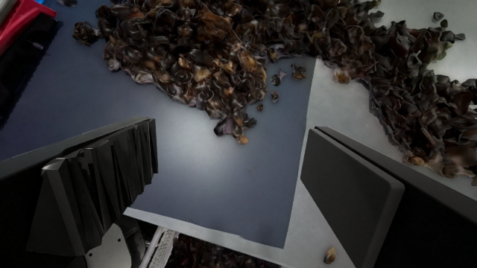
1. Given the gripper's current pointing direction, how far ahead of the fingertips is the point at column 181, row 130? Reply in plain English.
32.8 centimetres or so.
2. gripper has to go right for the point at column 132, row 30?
no
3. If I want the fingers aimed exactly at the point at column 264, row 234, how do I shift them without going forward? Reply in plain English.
You'd go 6.5 centimetres to the right and 30.6 centimetres down.
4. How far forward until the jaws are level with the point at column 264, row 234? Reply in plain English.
22.9 centimetres forward.
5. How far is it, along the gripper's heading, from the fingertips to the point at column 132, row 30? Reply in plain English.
35.2 centimetres in the pointing direction.
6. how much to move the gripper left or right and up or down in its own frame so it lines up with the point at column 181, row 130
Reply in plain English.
To line the gripper up with the point at column 181, row 130 in its own frame, it should move 13.5 centimetres to the left and 8.7 centimetres down.
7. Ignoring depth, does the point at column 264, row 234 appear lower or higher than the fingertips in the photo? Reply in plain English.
In the photo, the point at column 264, row 234 appears lower than the fingertips.
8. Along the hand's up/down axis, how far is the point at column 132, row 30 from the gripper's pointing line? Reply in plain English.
13.5 centimetres up relative to the gripper axis.
